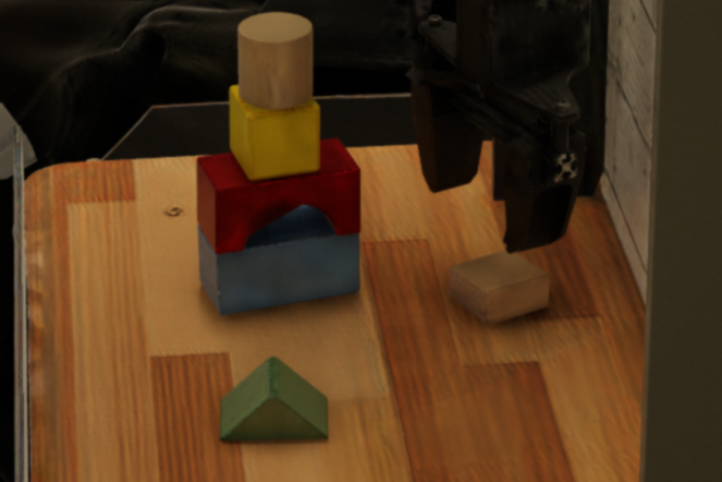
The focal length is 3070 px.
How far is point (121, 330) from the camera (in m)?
1.21
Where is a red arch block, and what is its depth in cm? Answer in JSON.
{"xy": [230, 217], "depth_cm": 120.0}
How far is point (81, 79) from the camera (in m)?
1.46
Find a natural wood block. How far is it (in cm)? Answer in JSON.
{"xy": [501, 273], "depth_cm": 122.1}
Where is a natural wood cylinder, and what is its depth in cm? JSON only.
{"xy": [264, 52], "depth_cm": 117.9}
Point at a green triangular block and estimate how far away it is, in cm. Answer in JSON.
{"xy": [254, 413], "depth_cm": 113.1}
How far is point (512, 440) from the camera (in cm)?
113.8
